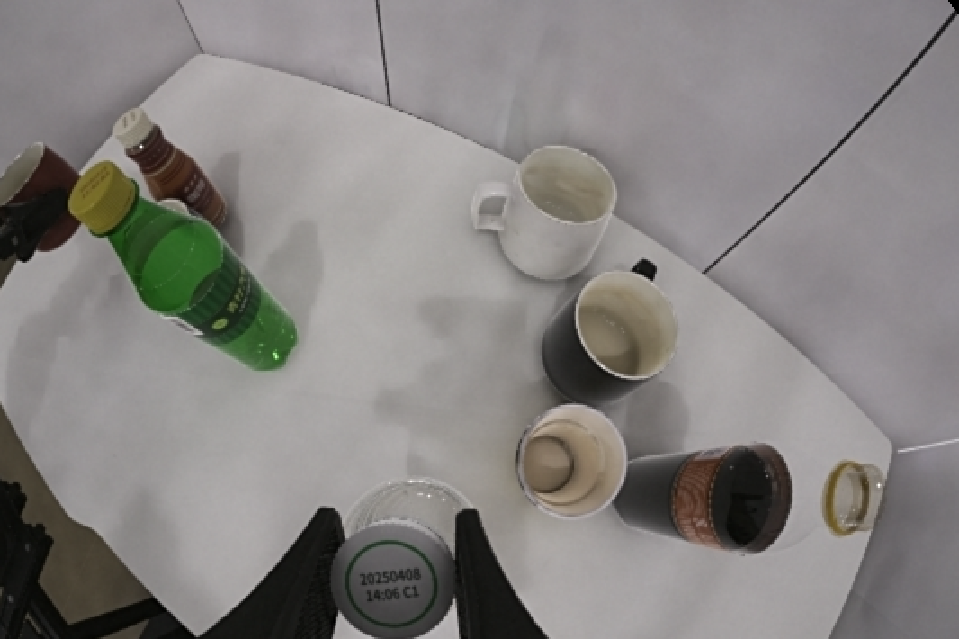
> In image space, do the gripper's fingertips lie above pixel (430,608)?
yes
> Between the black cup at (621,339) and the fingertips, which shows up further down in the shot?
the fingertips
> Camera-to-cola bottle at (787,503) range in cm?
13.7 cm
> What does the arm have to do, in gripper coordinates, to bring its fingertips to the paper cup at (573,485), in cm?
right 11.3 cm, down 12.9 cm and forward 16.4 cm
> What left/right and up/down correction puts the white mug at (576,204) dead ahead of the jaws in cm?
right 14.1 cm and up 6.9 cm
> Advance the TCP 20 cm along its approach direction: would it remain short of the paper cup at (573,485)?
no
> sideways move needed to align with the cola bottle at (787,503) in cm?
right 16.2 cm
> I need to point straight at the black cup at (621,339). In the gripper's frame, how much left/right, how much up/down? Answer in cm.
right 17.3 cm and down 4.3 cm
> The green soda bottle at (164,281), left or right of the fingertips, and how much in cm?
left 13.3 cm
